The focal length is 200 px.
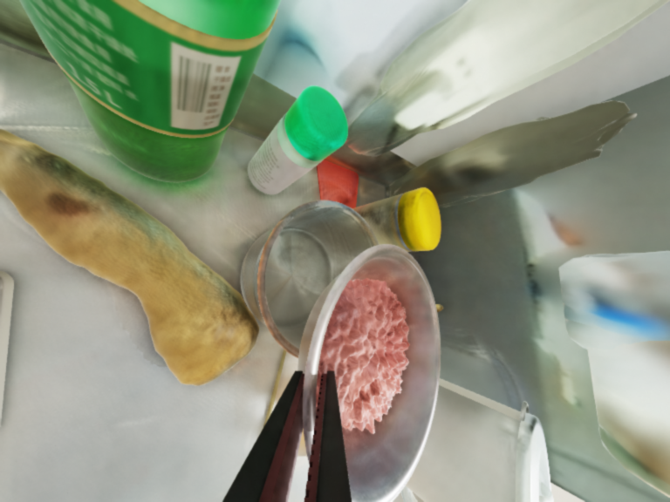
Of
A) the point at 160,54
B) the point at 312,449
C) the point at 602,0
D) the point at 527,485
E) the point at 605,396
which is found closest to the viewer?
the point at 312,449

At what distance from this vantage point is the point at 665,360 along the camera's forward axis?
7.69 inches

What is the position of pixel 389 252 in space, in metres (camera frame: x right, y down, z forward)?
(0.046, 0.001, 0.166)

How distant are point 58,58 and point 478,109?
339 millimetres

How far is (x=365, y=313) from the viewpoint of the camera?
0.548ft

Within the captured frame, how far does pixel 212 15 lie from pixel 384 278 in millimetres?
214

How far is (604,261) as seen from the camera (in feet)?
0.78

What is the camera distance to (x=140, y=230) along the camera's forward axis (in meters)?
0.18

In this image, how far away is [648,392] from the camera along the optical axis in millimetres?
198

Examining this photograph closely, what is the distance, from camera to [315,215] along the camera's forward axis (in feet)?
0.87

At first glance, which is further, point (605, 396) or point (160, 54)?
point (605, 396)

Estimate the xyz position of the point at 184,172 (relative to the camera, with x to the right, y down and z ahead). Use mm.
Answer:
(-156, -81, 202)

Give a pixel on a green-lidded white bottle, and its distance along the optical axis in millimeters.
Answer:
[283,160], 217 millimeters

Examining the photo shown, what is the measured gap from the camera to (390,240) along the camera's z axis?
0.959ft

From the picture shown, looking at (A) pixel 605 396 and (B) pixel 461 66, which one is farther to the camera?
(A) pixel 605 396

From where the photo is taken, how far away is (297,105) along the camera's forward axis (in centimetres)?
17.3

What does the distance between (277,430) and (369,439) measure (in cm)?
14.5

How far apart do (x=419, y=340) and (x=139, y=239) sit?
0.988 ft
